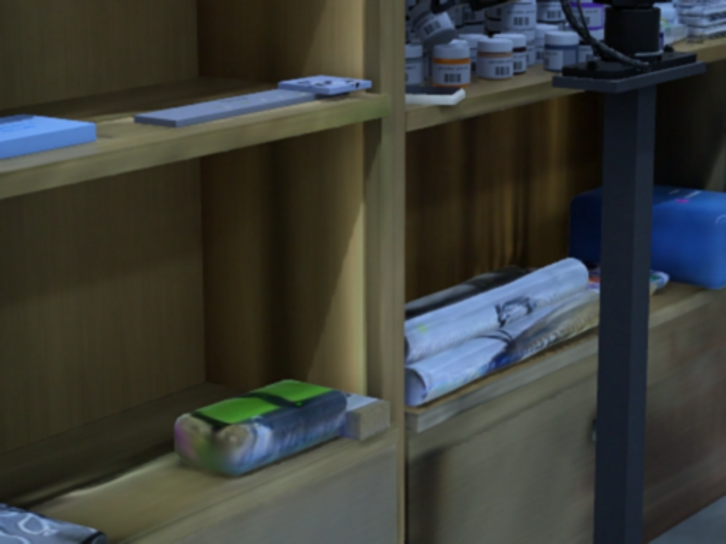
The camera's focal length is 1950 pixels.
**Question:** Camera distance of the paper roll at pixel column 526, row 298? Use a full sentence.
**Answer:** The camera is separated from the paper roll at pixel column 526, row 298 by 2.64 meters.

**Question:** Determine whether the rounded rectangular pack at pixel column 264, row 415 or the paper rolls at pixel column 577, row 316 is closer to the camera. Use a full sentence.
**Answer:** When the rounded rectangular pack at pixel column 264, row 415 and the paper rolls at pixel column 577, row 316 are compared by distance to the camera, the closer is the rounded rectangular pack.

**Question:** What depth does the camera see the flat rectangular slab at pixel column 280, row 97 at? Use a full sentence.
**Answer:** The flat rectangular slab at pixel column 280, row 97 has a depth from the camera of 2.20 meters.

**Question:** Distance, the paper rolls at pixel column 577, row 316 to the paper roll at pixel column 526, row 298? Use a full sentence.
**Answer:** The 3D distance between the paper rolls at pixel column 577, row 316 and the paper roll at pixel column 526, row 298 comes to 0.10 meters.

